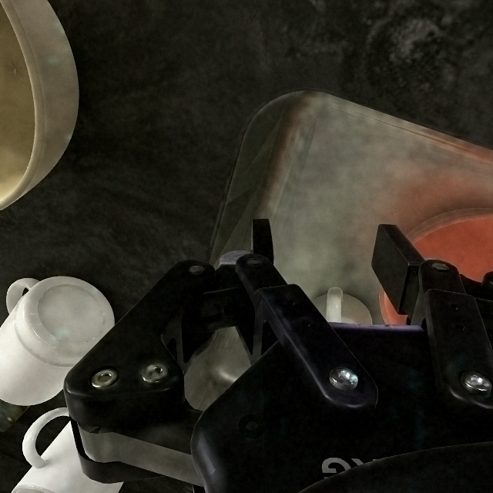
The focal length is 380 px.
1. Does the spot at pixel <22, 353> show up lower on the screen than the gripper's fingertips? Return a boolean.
true
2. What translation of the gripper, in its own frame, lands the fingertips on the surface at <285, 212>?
right: 0.4 cm / down: 7.1 cm / forward: 21.7 cm
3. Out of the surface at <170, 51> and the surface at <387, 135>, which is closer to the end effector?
the surface at <170, 51>
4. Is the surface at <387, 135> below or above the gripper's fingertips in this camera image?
above
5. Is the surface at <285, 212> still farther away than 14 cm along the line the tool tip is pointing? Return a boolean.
true
